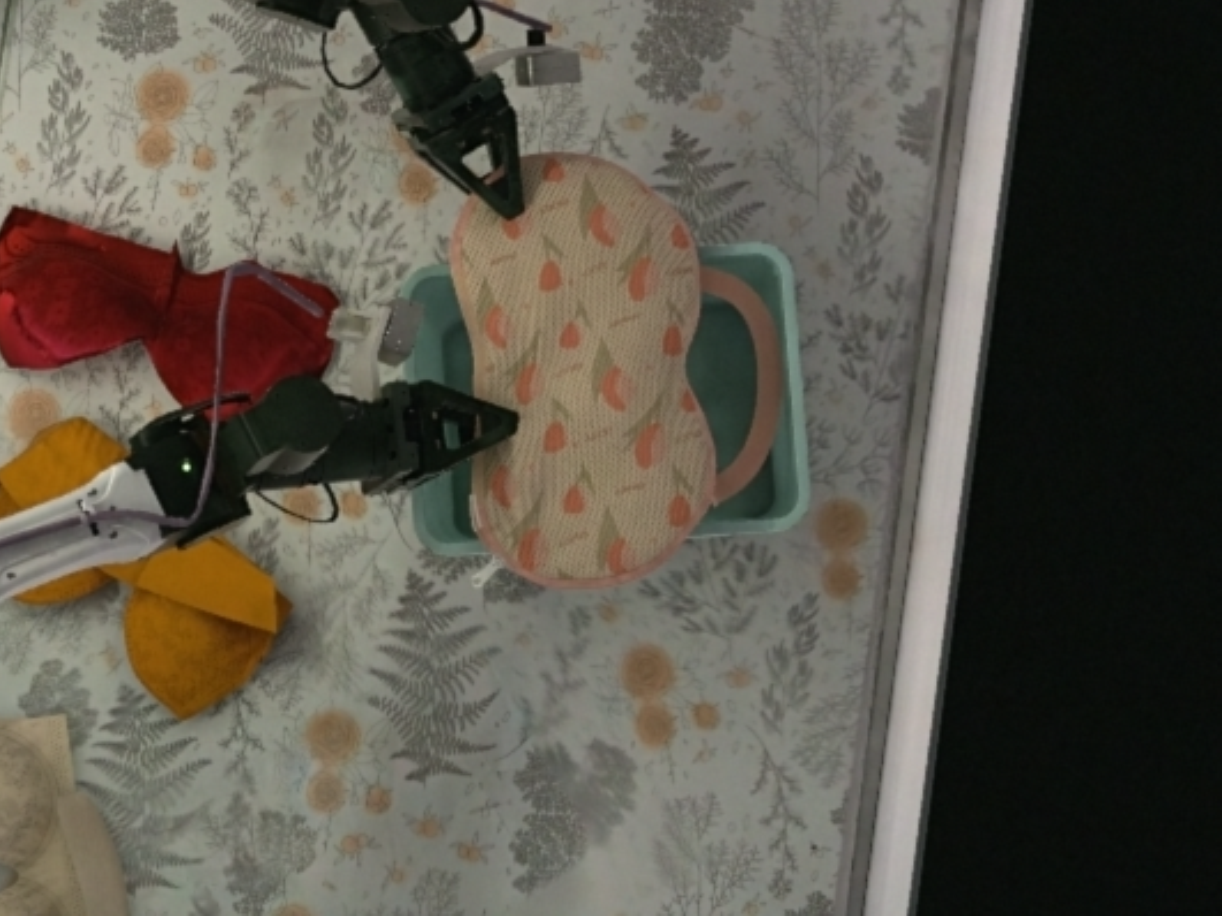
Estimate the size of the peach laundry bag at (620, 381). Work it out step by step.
Actual size ~ 30.5 cm
Edge pixels: (605, 159), (634, 579)
Size in pixels = sqrt((634 - 605)**2 + (579 - 159)**2) = 421 px
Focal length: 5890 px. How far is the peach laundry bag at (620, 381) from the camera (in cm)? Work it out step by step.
Depth = focal length * actual size / size in pixels = 5890 * 30.5 / 421 = 426.7 cm
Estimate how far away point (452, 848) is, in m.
4.365
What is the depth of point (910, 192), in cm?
441.8
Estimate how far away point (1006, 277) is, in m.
5.168
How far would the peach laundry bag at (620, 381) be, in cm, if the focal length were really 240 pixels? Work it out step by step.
Depth = focal length * actual size / size in pixels = 240 * 30.5 / 421 = 17.4 cm
